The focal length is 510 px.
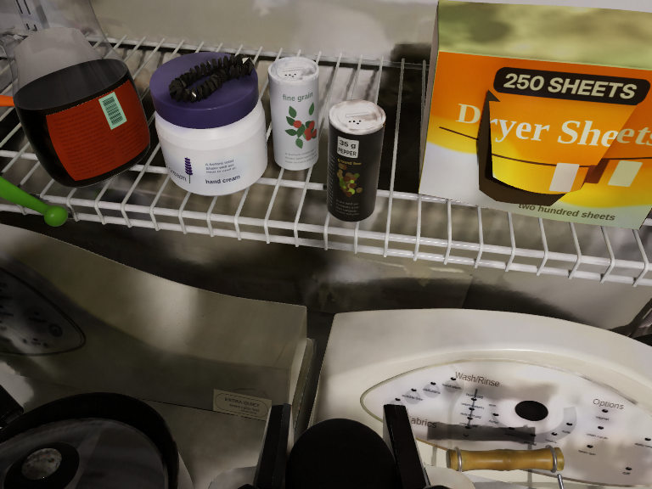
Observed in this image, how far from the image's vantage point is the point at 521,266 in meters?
0.42

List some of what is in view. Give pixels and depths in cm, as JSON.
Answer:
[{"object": "basket", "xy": [506, 461], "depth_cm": 47.1}, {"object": "white cylindrical container", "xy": [294, 104], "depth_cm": 41.3}, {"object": "plastic bottle", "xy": [49, 61], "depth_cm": 36.6}, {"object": "coiled hair tie", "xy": [177, 83], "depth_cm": 38.6}, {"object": "purple lidded white jar", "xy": [224, 171], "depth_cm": 42.0}, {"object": "black cylindrical container", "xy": [356, 183], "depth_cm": 38.6}]

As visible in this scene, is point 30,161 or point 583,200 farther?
point 30,161

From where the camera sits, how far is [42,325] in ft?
2.05

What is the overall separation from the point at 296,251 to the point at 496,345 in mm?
484

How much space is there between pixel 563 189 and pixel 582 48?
0.10 metres

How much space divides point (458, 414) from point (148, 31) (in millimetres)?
607

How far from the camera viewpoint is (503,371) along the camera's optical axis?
530mm

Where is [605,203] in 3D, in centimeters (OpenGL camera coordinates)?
(22.0, 3.2, -40.0)

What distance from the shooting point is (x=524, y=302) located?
3.171 feet

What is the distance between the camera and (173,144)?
40.6 cm

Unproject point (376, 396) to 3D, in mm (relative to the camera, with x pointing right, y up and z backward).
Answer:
(57, -171, -570)

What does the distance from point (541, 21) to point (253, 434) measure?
0.52 metres

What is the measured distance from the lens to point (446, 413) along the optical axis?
56.1 cm

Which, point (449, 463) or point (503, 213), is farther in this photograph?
point (503, 213)

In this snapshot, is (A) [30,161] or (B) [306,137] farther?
(A) [30,161]

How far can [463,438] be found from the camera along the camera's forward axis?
56.8cm

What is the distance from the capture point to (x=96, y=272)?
0.64 m
